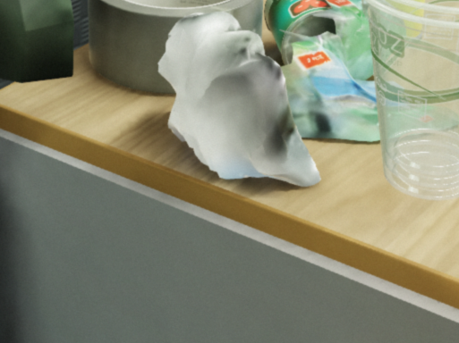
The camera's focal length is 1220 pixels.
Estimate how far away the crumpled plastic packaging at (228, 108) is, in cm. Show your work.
Physical size ≈ 8.9 cm
Edge pixels: (194, 13), (253, 176)
Apparent size = √((253 − 194)² + (176 − 13)²) = 173 px
Depth = focal length × physical size / apparent size = 1220 × 8.9 / 173 = 62.8 cm
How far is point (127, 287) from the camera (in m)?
0.671
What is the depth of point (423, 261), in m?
0.571
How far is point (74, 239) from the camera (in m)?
0.681
